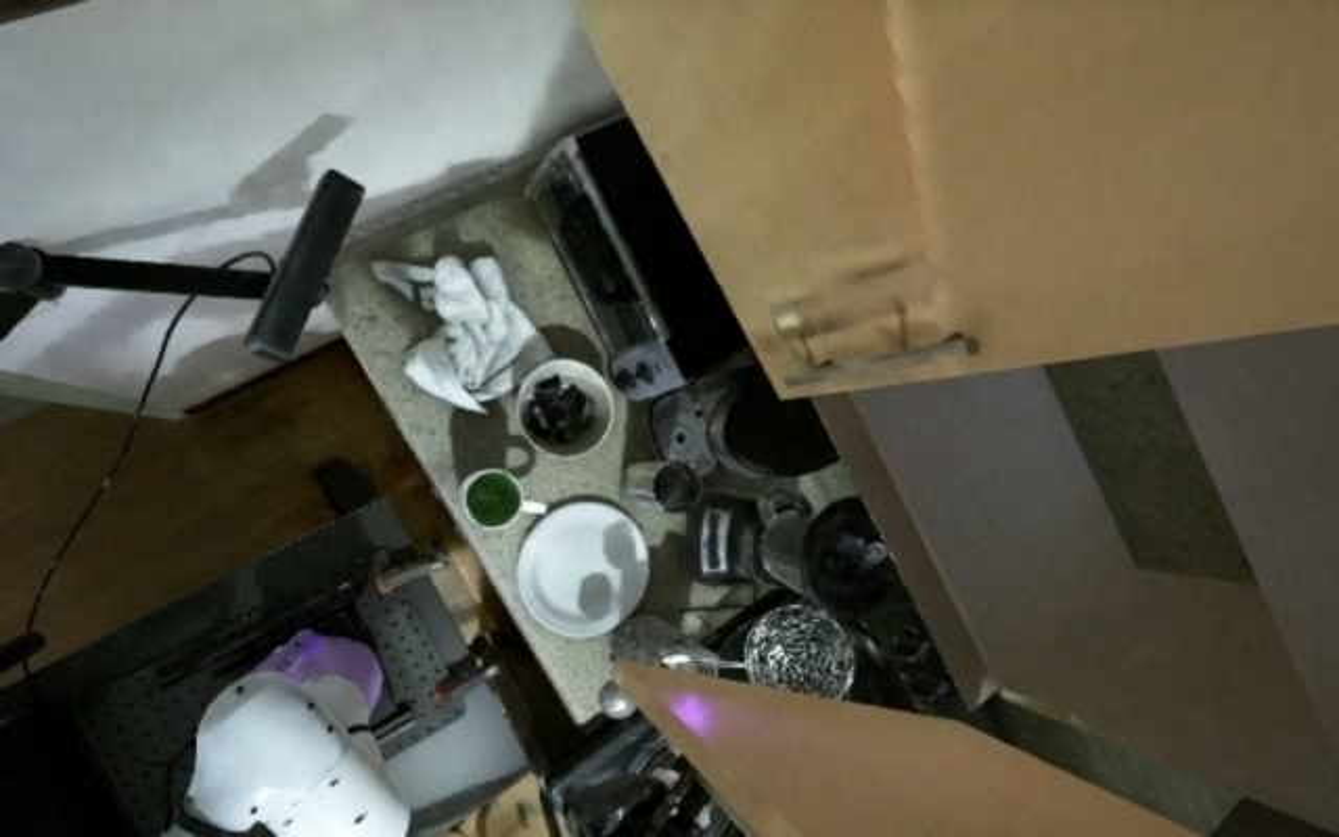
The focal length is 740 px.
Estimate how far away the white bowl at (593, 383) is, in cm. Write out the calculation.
True size ≈ 15.8 cm
Edges: (564, 359), (564, 458)
Size in the image = 458 − 359 = 99 px
Depth = focal length × true size ÷ size in the image = 740 × 15.8 ÷ 99 = 118.1 cm
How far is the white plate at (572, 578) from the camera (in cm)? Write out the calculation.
True size ≈ 22.3 cm
Edges: (582, 502), (582, 638)
Size in the image = 638 − 502 = 136 px
Depth = focal length × true size ÷ size in the image = 740 × 22.3 ÷ 136 = 121.3 cm
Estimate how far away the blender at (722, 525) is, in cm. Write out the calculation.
True size ≈ 16.1 cm
Edges: (721, 489), (724, 585)
Size in the image = √((724 − 721)² + (585 − 489)²) = 96 px
Depth = focal length × true size ÷ size in the image = 740 × 16.1 ÷ 96 = 124.1 cm
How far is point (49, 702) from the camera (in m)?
1.029
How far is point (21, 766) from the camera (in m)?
0.958
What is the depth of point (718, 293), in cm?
112.6
